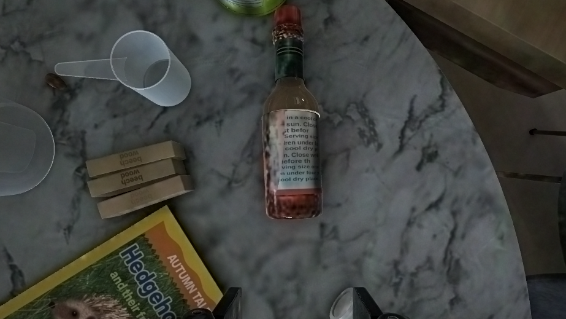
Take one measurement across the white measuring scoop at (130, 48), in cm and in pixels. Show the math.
Physical size ≈ 4.2 cm
Edges: (121, 82), (136, 30)
Size in the image = sqrt((136 - 121)^2 + (82 - 30)^2) = 54 px
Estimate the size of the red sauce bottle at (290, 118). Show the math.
Physical size ≈ 16.2 cm
Edges: (287, 23), (294, 219)
Size in the image = sqrt((294 - 287)^2 + (219 - 23)^2) = 196 px
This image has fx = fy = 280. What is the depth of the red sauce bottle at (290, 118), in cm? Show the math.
Depth = focal length * physical size / size in the image = 280 * 16.2 / 196 = 23.1 cm
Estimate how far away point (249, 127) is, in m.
0.27
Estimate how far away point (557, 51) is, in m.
0.30
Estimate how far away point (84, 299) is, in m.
0.26
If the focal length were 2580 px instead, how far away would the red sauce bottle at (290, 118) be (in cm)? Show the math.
Depth = focal length * physical size / size in the image = 2580 * 16.2 / 196 = 213.2 cm
